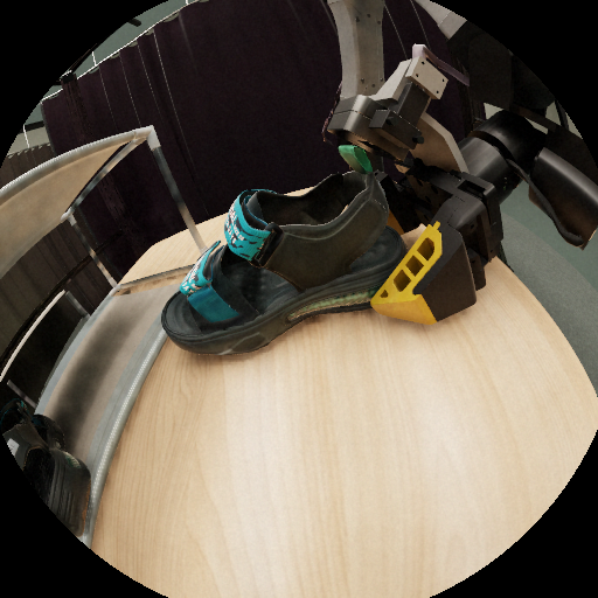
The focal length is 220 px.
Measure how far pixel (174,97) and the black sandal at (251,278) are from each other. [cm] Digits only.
156.9

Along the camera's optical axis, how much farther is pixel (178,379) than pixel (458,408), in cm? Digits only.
6.5

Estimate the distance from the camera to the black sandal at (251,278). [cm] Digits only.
17.2

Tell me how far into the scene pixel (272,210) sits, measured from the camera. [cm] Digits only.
15.1

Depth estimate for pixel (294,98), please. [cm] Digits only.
91.9

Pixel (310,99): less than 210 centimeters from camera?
yep

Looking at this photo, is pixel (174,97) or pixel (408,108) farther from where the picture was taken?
pixel (174,97)

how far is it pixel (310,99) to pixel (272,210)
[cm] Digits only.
130.4

